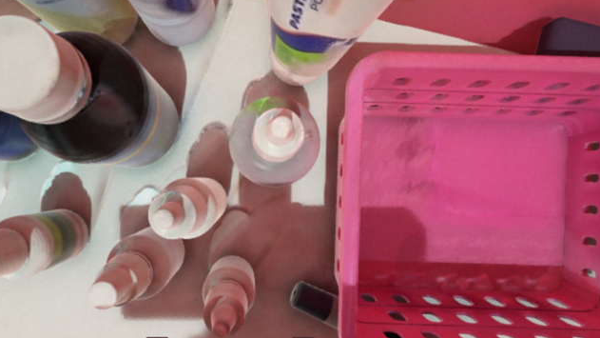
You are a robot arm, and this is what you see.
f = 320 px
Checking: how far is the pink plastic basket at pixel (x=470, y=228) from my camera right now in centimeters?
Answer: Approx. 19.8 cm
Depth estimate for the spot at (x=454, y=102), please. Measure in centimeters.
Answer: Approx. 17.6 cm
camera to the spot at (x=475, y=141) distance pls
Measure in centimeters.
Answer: Approx. 20.0 cm
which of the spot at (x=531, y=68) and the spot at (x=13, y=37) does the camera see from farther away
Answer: The spot at (x=531, y=68)
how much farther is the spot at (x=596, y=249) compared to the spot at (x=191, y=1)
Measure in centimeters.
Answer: Approx. 5.1 cm
